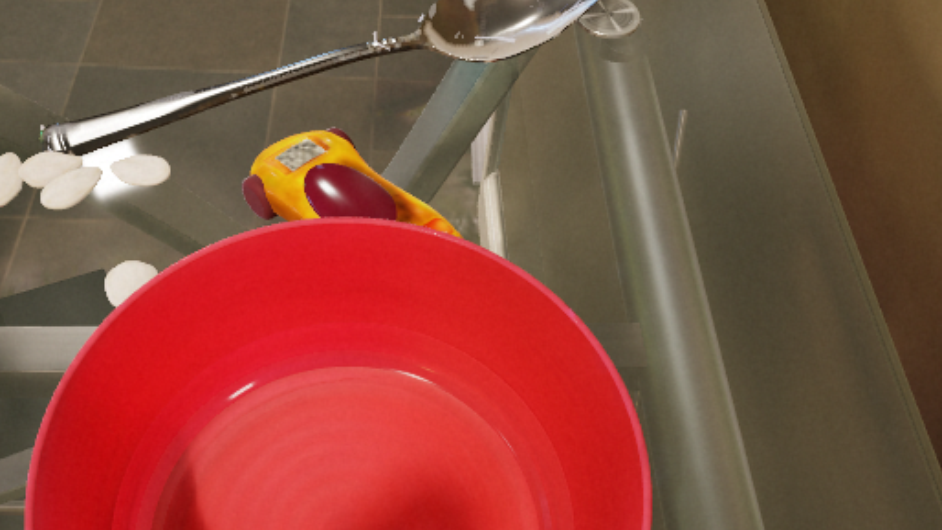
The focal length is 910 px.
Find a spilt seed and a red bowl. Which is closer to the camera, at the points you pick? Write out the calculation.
Spilt seed: at (50, 165), depth: about 27.5 cm
Red bowl: at (341, 397), depth: about 23.5 cm
Depths: 23.5 < 27.5
Closer: red bowl
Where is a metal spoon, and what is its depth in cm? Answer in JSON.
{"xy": [521, 19], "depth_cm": 32.5}
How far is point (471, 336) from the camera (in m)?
0.224
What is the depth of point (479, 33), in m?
0.324
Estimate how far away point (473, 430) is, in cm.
23.2
